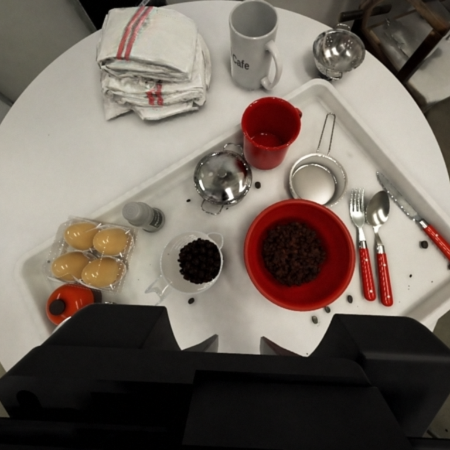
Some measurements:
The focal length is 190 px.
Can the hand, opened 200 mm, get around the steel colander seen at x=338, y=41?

yep

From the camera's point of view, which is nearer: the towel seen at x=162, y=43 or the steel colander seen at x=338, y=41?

That would be the towel.

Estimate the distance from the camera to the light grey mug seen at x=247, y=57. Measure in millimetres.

I'd estimate 335 mm.

